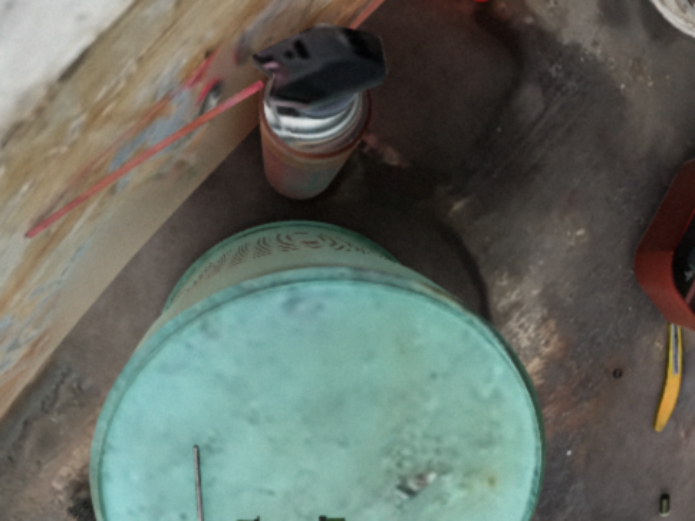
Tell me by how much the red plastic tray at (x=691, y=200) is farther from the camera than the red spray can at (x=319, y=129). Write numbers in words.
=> eighteen centimetres
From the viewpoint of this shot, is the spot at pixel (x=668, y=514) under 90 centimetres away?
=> yes
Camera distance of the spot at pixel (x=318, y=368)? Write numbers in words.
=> eighteen centimetres
